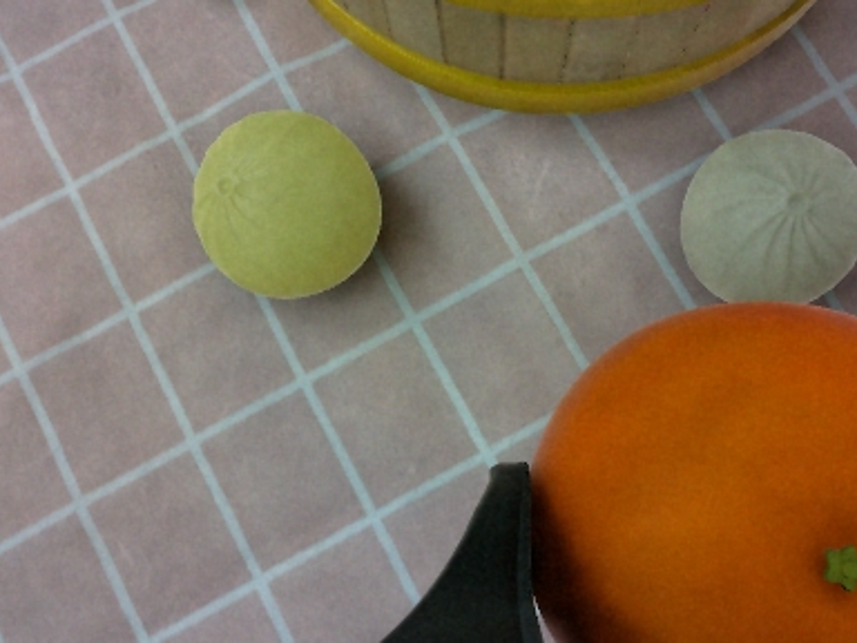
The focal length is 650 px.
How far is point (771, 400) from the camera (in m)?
0.086
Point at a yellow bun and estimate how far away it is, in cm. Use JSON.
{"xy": [289, 222], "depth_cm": 17.6}
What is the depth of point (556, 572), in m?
0.095
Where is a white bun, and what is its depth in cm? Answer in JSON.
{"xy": [786, 224], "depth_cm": 16.9}
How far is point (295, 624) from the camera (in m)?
0.195
